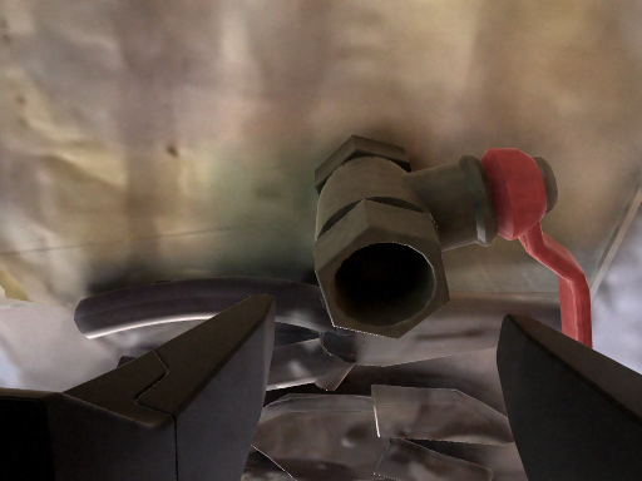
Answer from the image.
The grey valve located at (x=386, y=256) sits 13.0 cm from the camera.
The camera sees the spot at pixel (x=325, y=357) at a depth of 18.3 cm.
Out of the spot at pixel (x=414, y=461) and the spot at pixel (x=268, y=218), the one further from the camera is the spot at pixel (x=414, y=461).
